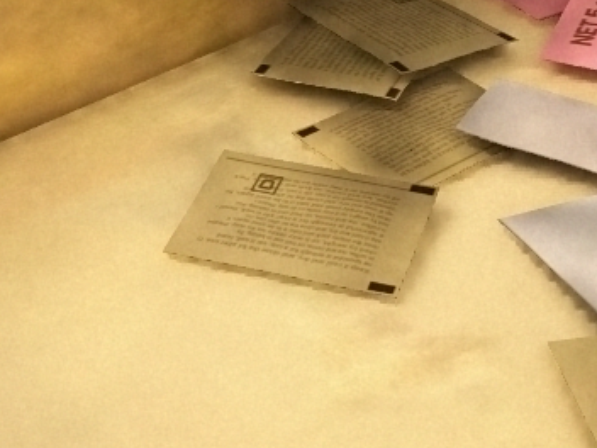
[request] Give me the depth of the spot at 190,75. (in mm) Tell me briefly.
[reply] Roughly 411mm.
[request] What distance is the spot at 311,321 from the camera at in mm? Tell me briefly.
[reply] 314mm or so.
[request] So how far away from us is the spot at 167,289 in this picture in mm? Tell me briefly.
[reply] 325mm, roughly.
[request] camera to the spot at 340,272 distance pls
(in mm) Tell me briefly.
[reply] Around 325mm.
[request] How far away does the spot at 217,280 sit from the point where this was shot in mm? Tell me briefly.
[reply] Looks like 327mm.
